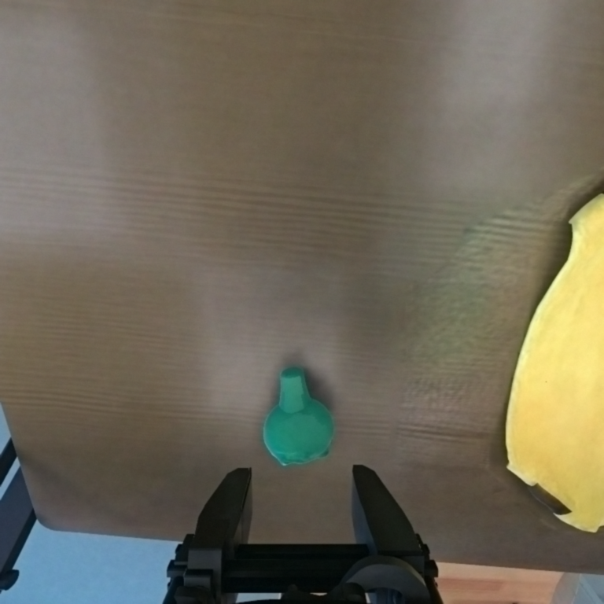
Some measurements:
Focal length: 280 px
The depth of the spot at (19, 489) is 0.240 m.
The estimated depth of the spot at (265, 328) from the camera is 0.176 m.
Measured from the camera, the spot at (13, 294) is 0.171 m away.
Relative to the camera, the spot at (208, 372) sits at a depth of 0.187 m.
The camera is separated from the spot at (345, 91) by 0.134 m.
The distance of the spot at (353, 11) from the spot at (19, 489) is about 0.415 m.
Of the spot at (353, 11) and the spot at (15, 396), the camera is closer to the spot at (353, 11).
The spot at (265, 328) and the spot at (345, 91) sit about 0.134 m from each other.
